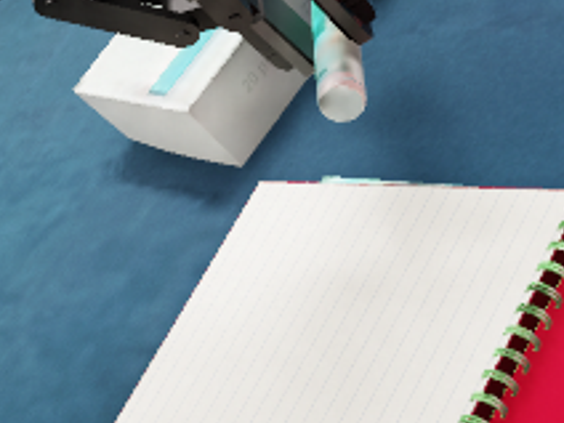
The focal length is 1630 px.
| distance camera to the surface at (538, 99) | 60.6 cm. |
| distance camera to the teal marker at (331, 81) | 56.1 cm. |
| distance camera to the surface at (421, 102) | 65.0 cm. |
